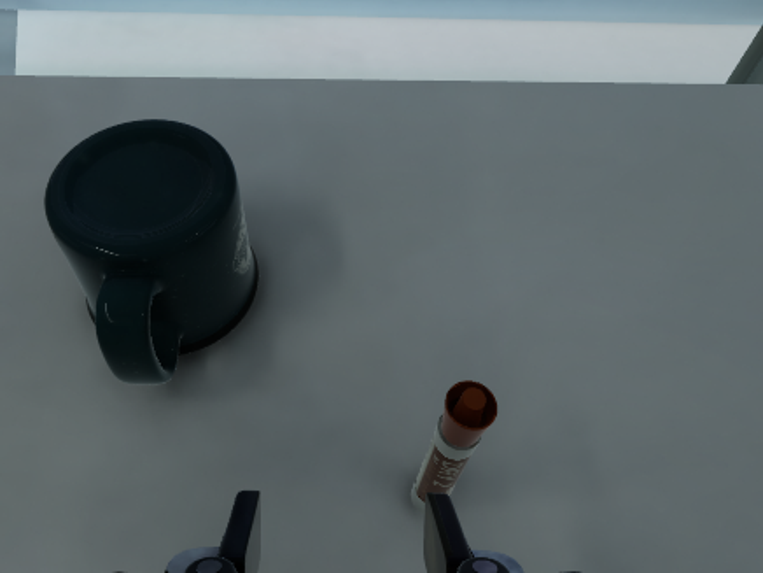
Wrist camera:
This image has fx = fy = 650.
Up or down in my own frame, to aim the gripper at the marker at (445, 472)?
down
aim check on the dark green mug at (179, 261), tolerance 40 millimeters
no
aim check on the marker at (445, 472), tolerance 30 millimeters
no
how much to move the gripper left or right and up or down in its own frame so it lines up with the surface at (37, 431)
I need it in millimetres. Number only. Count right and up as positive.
(-160, -33)
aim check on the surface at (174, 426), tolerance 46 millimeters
no
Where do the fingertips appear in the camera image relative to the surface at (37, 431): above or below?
below
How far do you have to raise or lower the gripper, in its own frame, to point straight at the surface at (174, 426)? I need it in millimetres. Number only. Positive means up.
-31
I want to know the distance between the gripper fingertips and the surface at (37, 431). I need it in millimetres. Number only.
219
